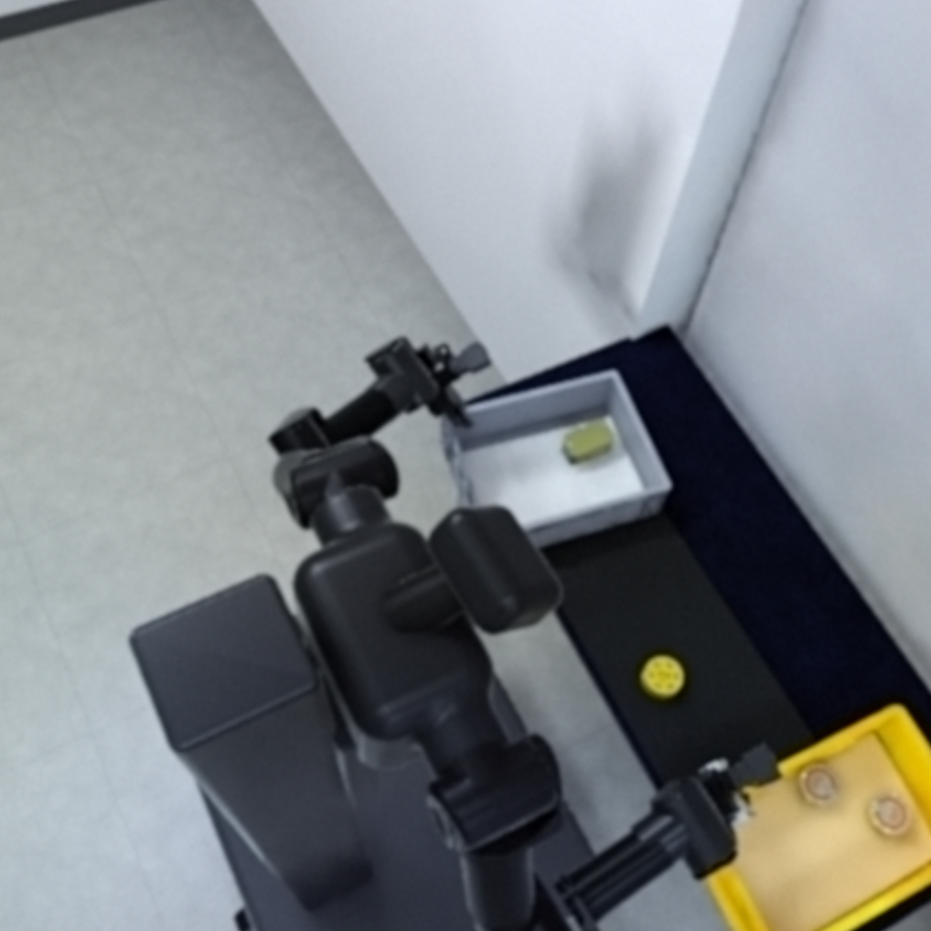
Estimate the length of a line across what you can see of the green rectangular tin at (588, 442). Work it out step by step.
Real size ≈ 11.6 cm
Edge pixels: (562, 453), (613, 433)
Size in the image = √((613 − 562)² + (453 − 433)²) = 55 px
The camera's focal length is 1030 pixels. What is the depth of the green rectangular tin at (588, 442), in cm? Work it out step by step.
Distance = focal length × real size / size in the image = 1030 × 11.6 / 55 = 217.2 cm
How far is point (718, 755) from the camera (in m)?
1.921
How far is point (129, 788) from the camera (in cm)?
253.9
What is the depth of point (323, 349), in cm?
320.6
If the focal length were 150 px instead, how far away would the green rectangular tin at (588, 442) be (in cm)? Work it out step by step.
Distance = focal length × real size / size in the image = 150 × 11.6 / 55 = 31.6 cm
